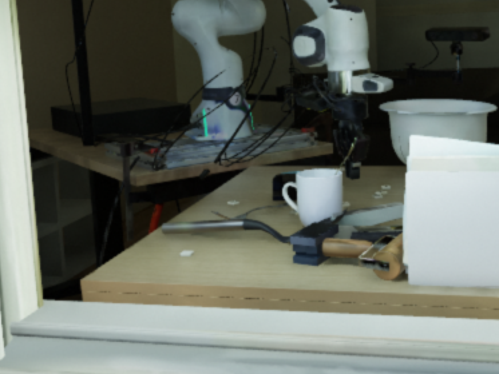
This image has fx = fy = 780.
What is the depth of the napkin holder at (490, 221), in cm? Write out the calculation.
Real span ≈ 15.9 cm
Opposite edges: (466, 172), (466, 286)
Span in pixels = 286 − 172 = 114 px
Depth = focal length × real span / span in pixels = 780 × 15.9 / 114 = 108.8 cm
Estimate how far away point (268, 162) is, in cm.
215.4
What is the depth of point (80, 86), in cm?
241.3
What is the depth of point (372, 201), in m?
1.583
